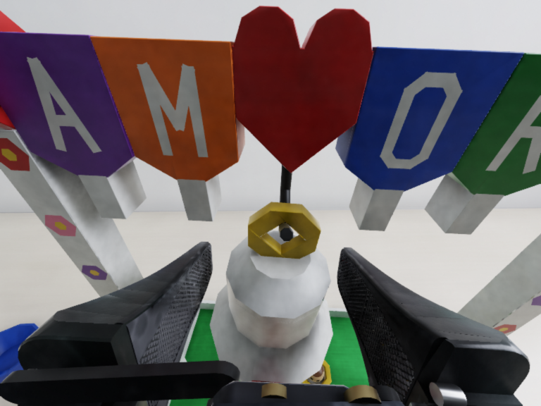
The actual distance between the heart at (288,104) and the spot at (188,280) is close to 0.080 meters.
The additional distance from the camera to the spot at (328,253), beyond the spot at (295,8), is 0.095 meters.
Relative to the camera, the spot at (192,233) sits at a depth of 0.409 meters.
